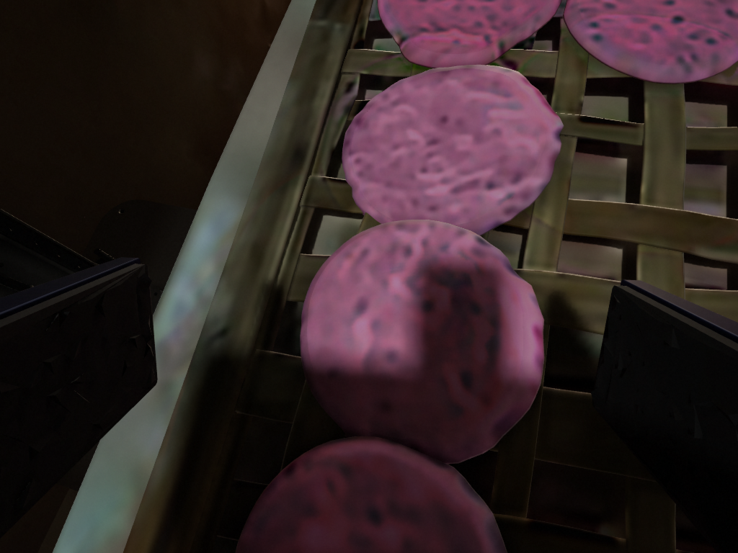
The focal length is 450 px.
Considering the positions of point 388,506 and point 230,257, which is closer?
point 388,506

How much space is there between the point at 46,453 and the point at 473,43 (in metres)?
0.195

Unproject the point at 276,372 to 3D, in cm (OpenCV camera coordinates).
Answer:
(-3.2, 3.3, 15.7)

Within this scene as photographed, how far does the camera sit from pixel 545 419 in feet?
0.464

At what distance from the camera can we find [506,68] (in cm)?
18.6

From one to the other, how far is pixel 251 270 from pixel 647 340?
12.8cm

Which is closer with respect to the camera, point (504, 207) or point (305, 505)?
point (305, 505)

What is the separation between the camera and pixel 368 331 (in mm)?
149

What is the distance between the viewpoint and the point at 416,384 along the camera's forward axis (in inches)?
5.61

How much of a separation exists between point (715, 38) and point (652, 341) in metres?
0.163

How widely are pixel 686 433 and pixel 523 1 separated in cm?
19.0

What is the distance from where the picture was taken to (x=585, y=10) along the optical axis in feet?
0.603

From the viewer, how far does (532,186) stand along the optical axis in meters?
0.161

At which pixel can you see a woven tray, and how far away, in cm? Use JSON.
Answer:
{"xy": [281, 212], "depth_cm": 17.3}

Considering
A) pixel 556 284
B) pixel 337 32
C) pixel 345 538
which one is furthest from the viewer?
pixel 337 32

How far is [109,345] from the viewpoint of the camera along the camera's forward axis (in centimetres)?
7.5

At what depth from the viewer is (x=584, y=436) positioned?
138 millimetres

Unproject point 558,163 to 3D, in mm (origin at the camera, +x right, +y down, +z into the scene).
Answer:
(71, -43, 170)

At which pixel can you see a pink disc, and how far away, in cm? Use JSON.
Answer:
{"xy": [416, 130], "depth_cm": 17.9}
